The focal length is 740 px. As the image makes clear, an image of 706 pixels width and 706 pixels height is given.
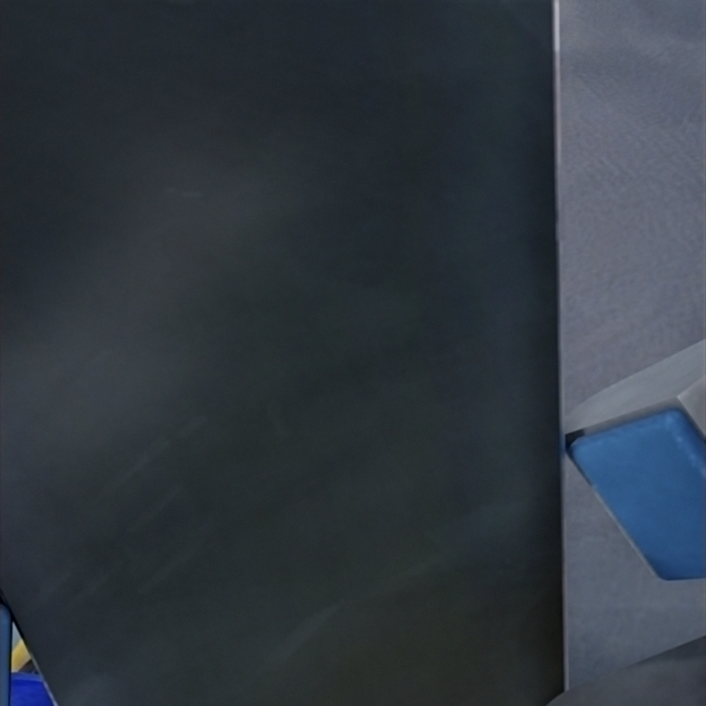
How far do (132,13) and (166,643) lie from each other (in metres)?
0.078

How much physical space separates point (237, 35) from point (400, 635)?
82 mm

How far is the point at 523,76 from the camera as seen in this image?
0.245 feet

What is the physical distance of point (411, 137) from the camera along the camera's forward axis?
0.076m

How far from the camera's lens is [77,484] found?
0.088 metres

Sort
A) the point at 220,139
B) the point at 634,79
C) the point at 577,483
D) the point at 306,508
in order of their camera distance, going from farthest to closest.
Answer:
the point at 634,79 > the point at 577,483 > the point at 306,508 > the point at 220,139

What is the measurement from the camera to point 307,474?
3.62 inches

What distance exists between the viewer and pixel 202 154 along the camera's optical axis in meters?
0.073

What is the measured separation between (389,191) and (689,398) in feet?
0.136

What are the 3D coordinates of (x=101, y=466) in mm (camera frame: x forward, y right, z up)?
(87, -30, -13)

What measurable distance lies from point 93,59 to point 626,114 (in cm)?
21.9

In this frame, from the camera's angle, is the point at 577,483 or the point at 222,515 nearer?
the point at 222,515

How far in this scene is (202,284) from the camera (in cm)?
7.9

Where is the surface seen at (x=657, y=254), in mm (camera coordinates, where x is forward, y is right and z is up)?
(208, 86, 28)

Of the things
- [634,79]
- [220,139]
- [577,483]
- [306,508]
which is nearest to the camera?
[220,139]

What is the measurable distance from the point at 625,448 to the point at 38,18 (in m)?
0.078

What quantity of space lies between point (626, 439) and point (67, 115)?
0.235 ft

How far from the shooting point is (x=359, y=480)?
0.094 m

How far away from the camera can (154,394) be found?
3.32 inches

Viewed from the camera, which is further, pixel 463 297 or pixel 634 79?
pixel 634 79

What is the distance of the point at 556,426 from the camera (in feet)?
0.309

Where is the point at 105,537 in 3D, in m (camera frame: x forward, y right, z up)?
(0.092, -0.031, -0.023)
